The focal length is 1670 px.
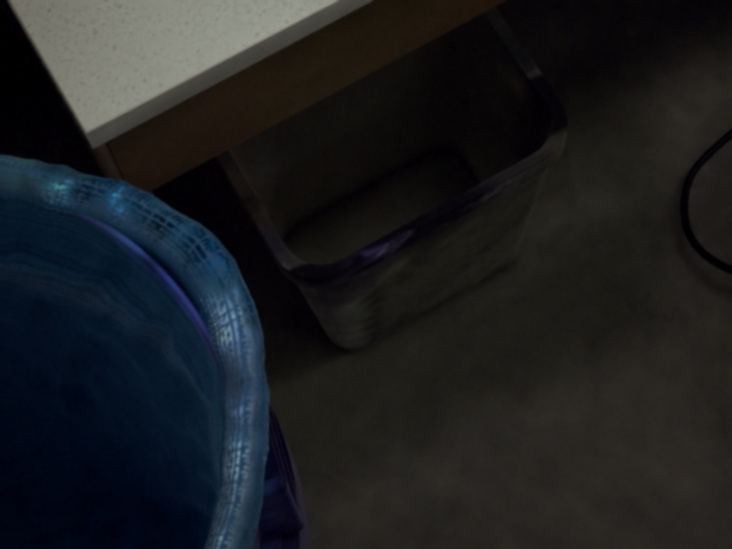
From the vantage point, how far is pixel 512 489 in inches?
78.83

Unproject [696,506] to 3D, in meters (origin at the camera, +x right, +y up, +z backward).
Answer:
(0.393, -0.276, -1.982)

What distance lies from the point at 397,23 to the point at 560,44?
0.85m

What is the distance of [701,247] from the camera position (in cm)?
204.4

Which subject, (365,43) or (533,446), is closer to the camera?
(365,43)

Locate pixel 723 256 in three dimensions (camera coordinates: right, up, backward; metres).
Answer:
(0.449, 0.022, -2.089)

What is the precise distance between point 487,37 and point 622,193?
14.87 inches

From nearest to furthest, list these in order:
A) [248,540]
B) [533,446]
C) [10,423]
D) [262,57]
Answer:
1. [248,540]
2. [262,57]
3. [10,423]
4. [533,446]

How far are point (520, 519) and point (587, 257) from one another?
0.35m

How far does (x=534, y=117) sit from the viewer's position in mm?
1829

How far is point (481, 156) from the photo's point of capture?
207.2cm

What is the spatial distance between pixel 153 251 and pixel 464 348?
86.9cm

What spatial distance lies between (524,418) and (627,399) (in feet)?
0.42

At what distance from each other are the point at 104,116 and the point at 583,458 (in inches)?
37.69

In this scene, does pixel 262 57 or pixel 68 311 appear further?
pixel 68 311

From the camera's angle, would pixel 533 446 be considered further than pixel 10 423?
Yes

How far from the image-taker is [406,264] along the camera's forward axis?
1843 millimetres

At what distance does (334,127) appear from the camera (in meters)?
1.97

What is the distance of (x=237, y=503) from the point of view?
3.834 ft

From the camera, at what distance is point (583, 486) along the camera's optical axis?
199.8 centimetres

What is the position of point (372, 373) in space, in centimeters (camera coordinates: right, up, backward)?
(0.8, -12.2, -206.3)

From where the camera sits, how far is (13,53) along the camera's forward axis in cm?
224.6

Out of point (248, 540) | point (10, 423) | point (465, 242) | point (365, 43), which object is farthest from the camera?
point (465, 242)
